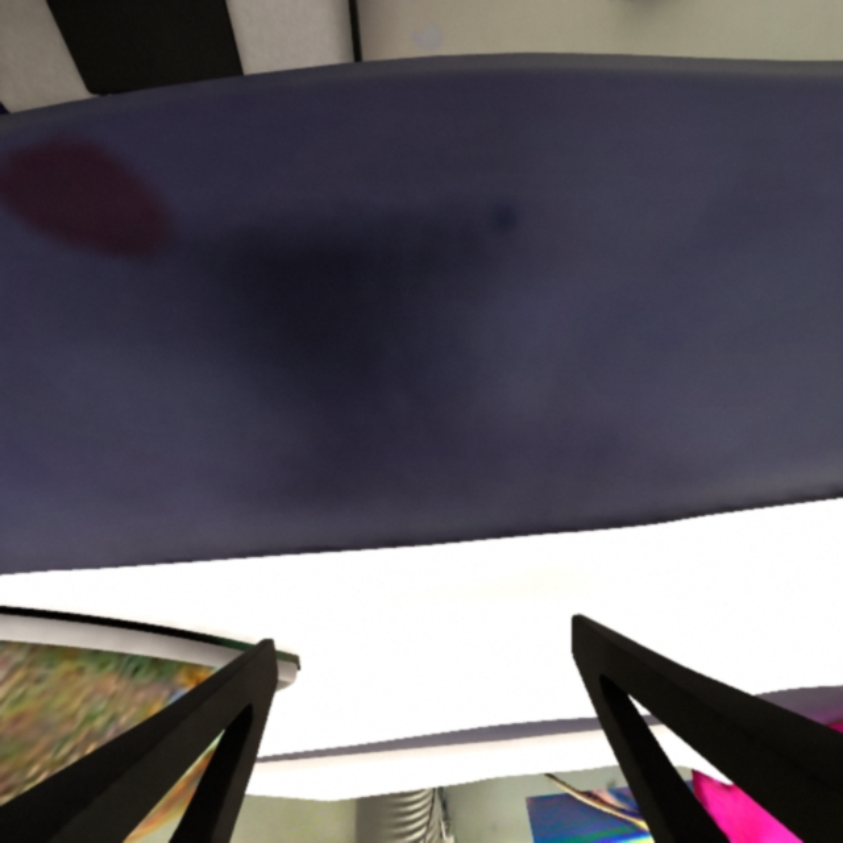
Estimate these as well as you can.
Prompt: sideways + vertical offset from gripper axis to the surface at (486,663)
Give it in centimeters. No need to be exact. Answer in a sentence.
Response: The sideways and vertical offset from the gripper's axis to the surface at (486,663) is 3 centimeters to the right and 5 centimeters down.

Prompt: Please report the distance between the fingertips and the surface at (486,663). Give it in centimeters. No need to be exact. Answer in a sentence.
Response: From the end effector fingertips to the surface at (486,663) it is 8 centimeters.

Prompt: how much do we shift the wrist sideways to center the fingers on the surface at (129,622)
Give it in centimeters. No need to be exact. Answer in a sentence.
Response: The horizontal offset in the image from the tool tip to the surface at (129,622) is 10 centimeters to the left.

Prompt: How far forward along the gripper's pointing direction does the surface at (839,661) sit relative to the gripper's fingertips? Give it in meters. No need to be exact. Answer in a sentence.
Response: Along the tool axis, the surface at (839,661) sits beyond the tool tip by 0.07 meters.

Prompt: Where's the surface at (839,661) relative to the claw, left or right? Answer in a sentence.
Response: Aligning the TCP with the surface at (839,661) requires a shift to the right.

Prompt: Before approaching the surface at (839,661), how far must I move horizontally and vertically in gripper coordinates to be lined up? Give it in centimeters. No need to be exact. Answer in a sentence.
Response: In the gripper's frame, pointing the fingers straight at the surface at (839,661) calls for a shift of 24 centimeters to the right and 8 centimeters down.

